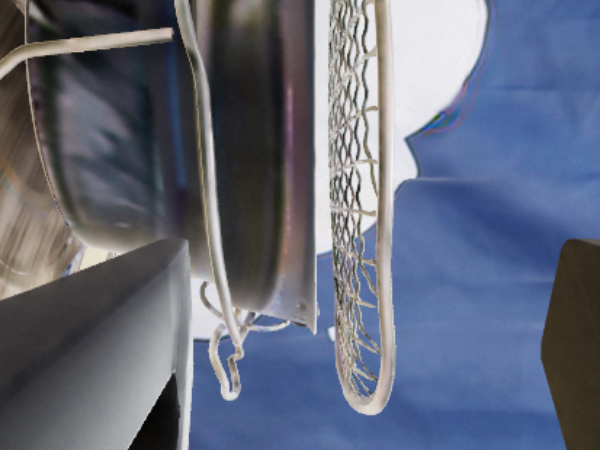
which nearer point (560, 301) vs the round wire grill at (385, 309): Point (560, 301).
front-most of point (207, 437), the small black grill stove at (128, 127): The small black grill stove at (128, 127).
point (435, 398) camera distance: 70.8 cm.
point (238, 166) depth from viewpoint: 24.0 cm.
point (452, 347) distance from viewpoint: 68.9 cm.
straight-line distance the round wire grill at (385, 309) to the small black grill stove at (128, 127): 10.6 cm.
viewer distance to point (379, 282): 22.2 cm.
